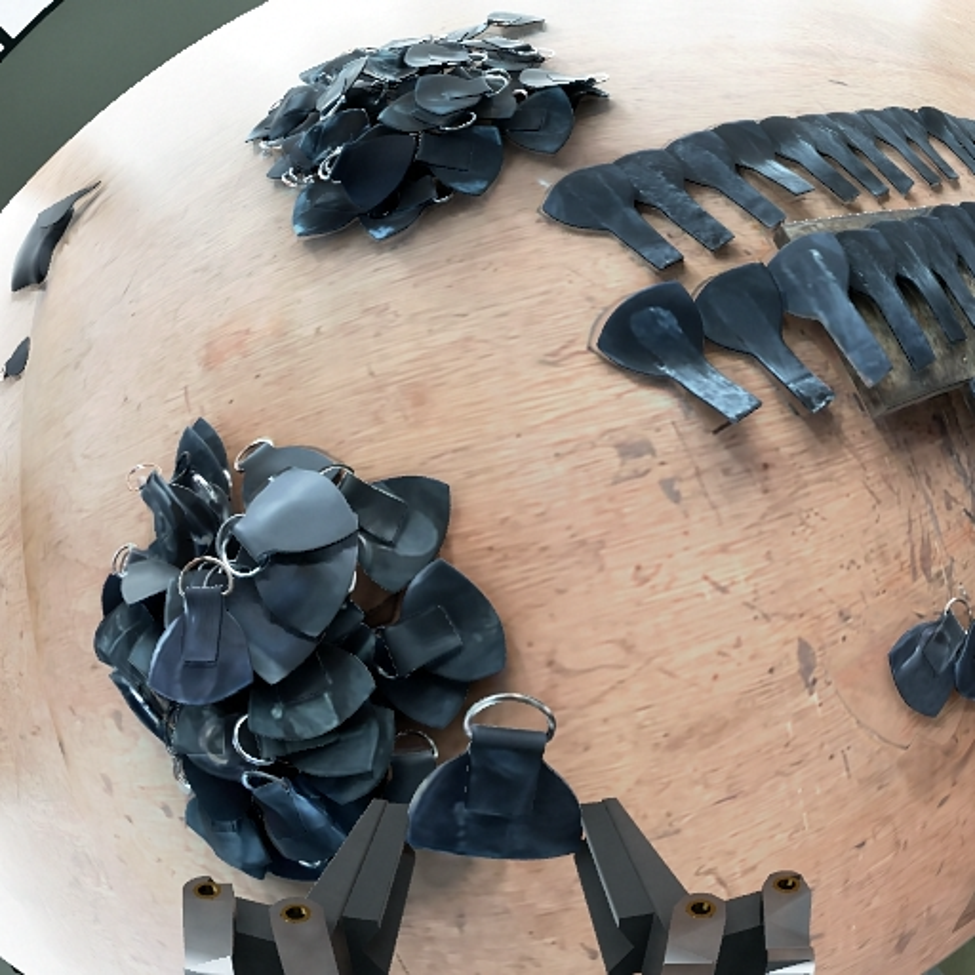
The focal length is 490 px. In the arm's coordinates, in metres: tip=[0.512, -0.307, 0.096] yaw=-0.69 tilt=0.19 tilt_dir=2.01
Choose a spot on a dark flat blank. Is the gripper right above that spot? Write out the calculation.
Dark flat blank: pixel (798, 263)
Spot straight below the gripper: (518, 761)
Error right in the picture ≈ 0.147 m
Error up in the picture ≈ 0.226 m
Picture right, in the arm's axes = (cos(yaw), sin(yaw)) = (cos(-0.69), sin(-0.69)) = (0.771, -0.637)
Picture up, in the arm's axes = (-sin(yaw), cos(yaw)) = (0.637, 0.771)
Move = error right × picture right + error up × picture up = 0.147 × (0.771, -0.637) + 0.226 × (0.637, 0.771) = (0.257, 0.081) m
New position = tip + move = (0.512, -0.307) + (0.257, 0.081) = (0.769, -0.226) m
Length of the move = √(0.257² + 0.081²) = 0.269 m
Lined up (within 0.02 m)? 0.269 ≥ 0.02, so no
